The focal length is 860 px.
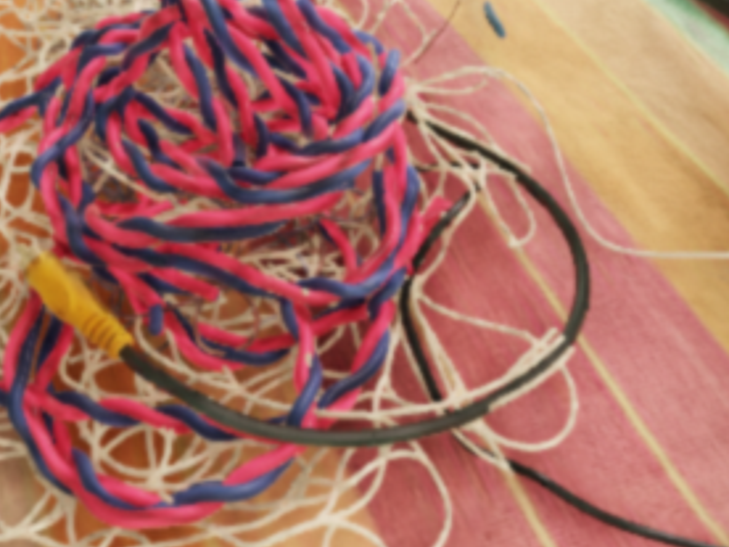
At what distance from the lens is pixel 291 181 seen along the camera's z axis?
20.9 centimetres

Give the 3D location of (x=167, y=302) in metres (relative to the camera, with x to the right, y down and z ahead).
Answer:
(-0.058, 0.008, 0.245)

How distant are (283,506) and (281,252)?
82mm

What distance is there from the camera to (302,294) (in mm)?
232

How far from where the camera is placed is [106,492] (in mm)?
207

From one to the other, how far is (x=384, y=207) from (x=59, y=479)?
0.379 ft

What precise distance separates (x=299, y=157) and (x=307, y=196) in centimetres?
1.0

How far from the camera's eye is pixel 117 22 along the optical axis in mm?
262

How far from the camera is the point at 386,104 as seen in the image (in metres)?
0.232

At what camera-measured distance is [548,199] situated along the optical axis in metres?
0.279

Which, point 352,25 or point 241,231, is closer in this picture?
point 241,231

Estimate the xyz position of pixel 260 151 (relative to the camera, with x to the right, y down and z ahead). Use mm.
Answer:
(-33, -38, 264)

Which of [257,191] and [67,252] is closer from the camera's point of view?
[257,191]

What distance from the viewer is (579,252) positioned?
0.875ft

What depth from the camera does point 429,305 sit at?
267 millimetres

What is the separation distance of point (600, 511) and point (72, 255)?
0.513ft

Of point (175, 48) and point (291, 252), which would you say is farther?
point (291, 252)
